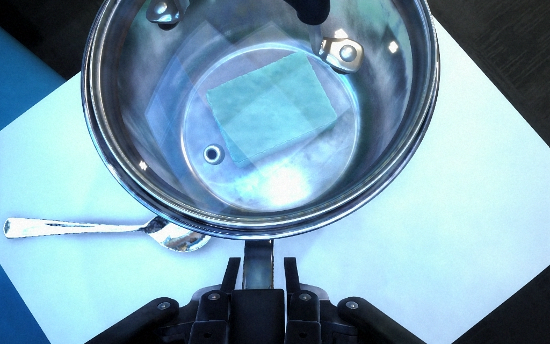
Along the gripper's pointing direction, would the silver spoon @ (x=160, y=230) lie beyond a 4 centimetres advance? Reply YES or NO.
YES

Q: lateral offset of the silver spoon from the end effector's fingertips. [centimetres]
left: 8.5 centimetres

